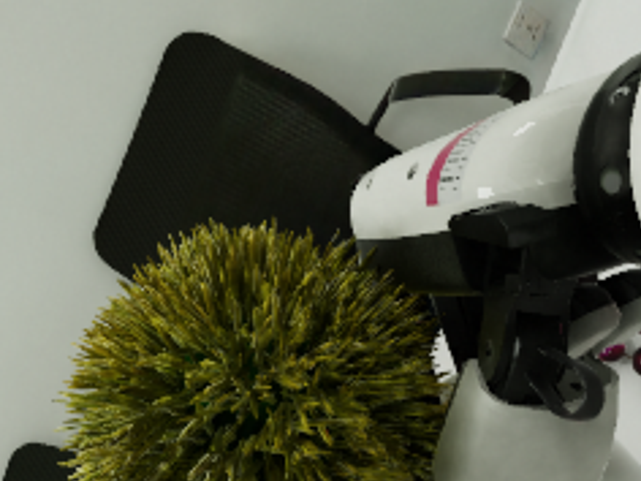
When the potted plant at (291, 449) and pixel (427, 17) are compared by camera distance, the farther is pixel (427, 17).
When pixel (490, 110) and pixel (145, 218) are compared by camera distance, the farther is pixel (490, 110).
When pixel (577, 479) and pixel (286, 161) are compared by camera distance, the farther is pixel (286, 161).
The potted plant at (291, 449) and pixel (286, 161) are 1.067 m apart.
